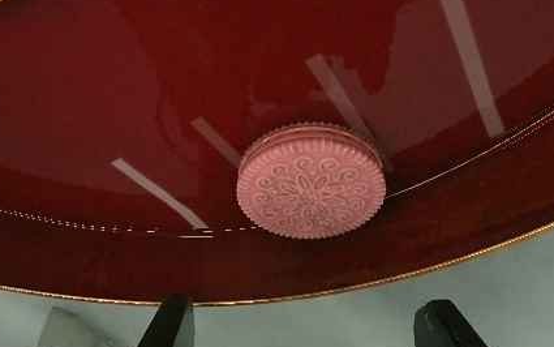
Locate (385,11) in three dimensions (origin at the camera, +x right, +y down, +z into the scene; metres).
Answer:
(0.024, -0.035, 0.094)

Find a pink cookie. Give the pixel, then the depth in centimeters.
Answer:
(277,181), 12.2 centimeters

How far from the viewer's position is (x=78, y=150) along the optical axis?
12.7 centimetres

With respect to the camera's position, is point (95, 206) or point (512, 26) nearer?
point (512, 26)

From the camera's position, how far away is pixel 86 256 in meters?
0.153

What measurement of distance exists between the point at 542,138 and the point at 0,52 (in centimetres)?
14.1

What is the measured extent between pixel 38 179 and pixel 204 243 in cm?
6.0

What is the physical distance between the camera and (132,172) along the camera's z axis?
0.134 meters

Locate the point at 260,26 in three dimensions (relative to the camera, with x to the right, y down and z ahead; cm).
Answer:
(-0.4, -3.3, 9.7)

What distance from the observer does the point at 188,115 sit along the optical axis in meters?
0.116

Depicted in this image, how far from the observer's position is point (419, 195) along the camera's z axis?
0.441ft

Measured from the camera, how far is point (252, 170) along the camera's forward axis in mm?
118

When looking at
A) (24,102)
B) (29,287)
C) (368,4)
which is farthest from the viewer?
(29,287)

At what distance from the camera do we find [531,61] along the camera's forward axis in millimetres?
102

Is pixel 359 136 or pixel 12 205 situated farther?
pixel 12 205

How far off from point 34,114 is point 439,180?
0.120 m

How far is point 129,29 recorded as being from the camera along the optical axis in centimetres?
9.8

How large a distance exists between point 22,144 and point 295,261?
0.094 metres
